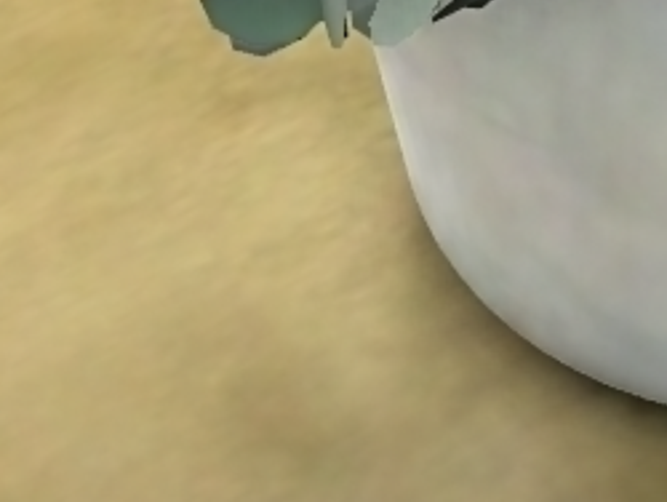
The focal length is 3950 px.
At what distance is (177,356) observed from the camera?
439 mm

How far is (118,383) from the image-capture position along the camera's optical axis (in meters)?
0.438

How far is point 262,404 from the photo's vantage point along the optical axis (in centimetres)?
43.3

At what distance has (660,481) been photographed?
420mm

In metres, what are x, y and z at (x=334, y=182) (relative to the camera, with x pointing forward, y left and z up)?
(0.451, 0.000, 0.008)

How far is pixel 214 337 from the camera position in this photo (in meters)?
0.440

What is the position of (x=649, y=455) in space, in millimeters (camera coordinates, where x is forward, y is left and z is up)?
(422, -34, -22)

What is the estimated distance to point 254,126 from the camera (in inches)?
18.04

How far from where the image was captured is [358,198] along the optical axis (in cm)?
44.9

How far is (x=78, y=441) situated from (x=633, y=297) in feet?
0.218

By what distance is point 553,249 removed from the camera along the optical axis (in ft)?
1.338

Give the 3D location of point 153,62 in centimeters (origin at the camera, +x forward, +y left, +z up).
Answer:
(46.6, 2.1, 2.2)

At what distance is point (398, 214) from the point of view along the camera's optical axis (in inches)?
17.60
